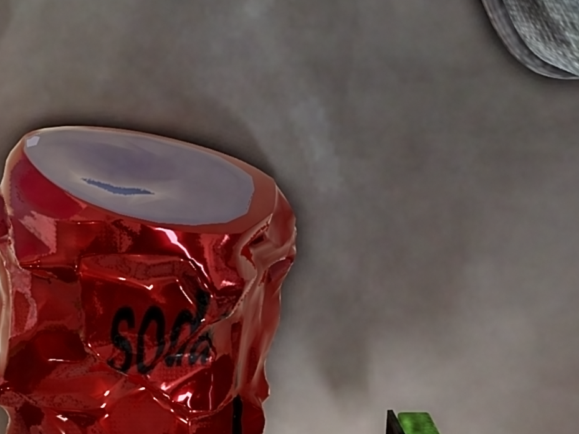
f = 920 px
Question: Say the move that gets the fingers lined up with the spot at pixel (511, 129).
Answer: right by 2.8 inches, then up by 2.4 inches

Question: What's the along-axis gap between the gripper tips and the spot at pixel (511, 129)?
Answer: 0.3 inches

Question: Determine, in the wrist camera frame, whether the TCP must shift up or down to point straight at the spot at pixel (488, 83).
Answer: up

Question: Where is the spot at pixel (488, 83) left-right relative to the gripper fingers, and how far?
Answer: right by 2.5 inches

